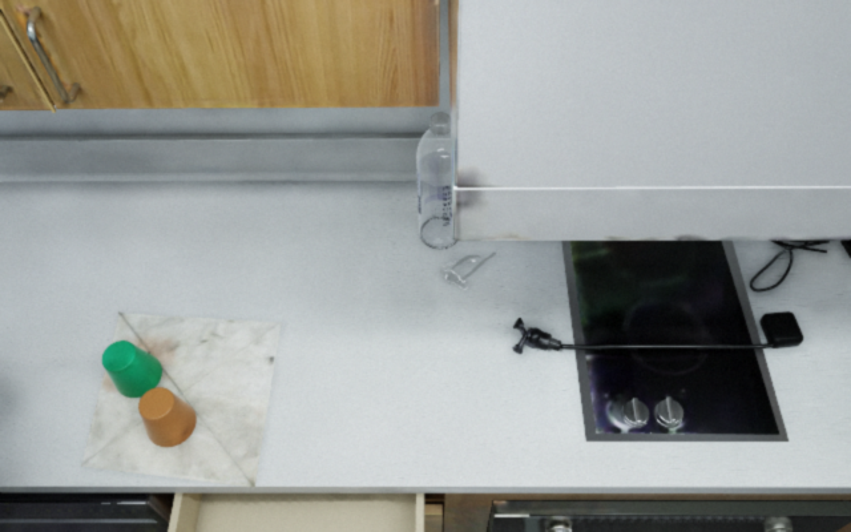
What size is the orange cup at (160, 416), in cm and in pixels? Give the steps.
Real size ≈ 9.6 cm
Opposite edges: (139, 401), (188, 436)
Size in pixels = sqrt((188 - 139)^2 + (436 - 401)^2) = 60 px
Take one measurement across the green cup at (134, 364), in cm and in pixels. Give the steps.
Real size ≈ 7.1 cm
Opposite edges: (111, 379), (151, 354)
Size in pixels = sqrt((151 - 111)^2 + (379 - 354)^2) = 47 px
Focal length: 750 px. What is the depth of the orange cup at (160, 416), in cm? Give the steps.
Depth = focal length * real size / size in pixels = 750 * 9.6 / 60 = 120.0 cm
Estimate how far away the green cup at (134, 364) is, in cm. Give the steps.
Depth = focal length * real size / size in pixels = 750 * 7.1 / 47 = 113.3 cm
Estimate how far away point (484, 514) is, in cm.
130.9
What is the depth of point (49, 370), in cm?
124.0
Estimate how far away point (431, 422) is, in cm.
118.0
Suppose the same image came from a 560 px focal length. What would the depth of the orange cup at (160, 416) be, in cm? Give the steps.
Depth = focal length * real size / size in pixels = 560 * 9.6 / 60 = 89.6 cm
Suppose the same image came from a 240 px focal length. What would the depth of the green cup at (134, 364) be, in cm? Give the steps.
Depth = focal length * real size / size in pixels = 240 * 7.1 / 47 = 36.3 cm
